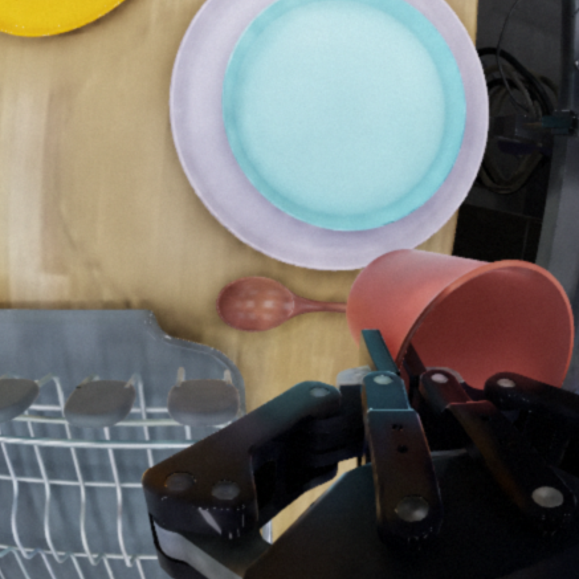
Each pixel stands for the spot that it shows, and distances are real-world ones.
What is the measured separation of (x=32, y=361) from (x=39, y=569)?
24.0 cm

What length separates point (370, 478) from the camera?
0.089 metres

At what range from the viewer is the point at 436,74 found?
323 mm

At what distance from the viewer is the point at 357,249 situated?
13.91 inches

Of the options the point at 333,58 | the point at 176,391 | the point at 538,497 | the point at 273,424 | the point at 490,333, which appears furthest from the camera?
the point at 333,58

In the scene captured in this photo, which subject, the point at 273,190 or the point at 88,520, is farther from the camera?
the point at 88,520

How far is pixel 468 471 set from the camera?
88mm

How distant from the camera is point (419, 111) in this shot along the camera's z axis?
0.330m

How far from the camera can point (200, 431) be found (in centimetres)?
35.2

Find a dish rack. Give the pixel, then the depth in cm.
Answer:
(37, 550), 32.4 cm

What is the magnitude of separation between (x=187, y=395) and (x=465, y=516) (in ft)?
0.639

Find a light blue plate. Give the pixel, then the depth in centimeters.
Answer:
(358, 69), 31.3 centimeters

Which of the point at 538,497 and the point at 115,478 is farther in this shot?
the point at 115,478

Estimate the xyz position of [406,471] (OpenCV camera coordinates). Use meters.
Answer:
(0.022, 0.035, 0.081)

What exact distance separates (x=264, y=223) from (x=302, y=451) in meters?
0.238

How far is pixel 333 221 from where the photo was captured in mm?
331

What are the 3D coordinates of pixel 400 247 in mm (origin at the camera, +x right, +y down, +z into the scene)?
(86, -32, 348)

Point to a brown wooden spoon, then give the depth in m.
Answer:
(263,309), 0.358 m

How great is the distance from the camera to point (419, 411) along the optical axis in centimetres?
12.7

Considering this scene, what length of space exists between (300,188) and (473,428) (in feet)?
0.863
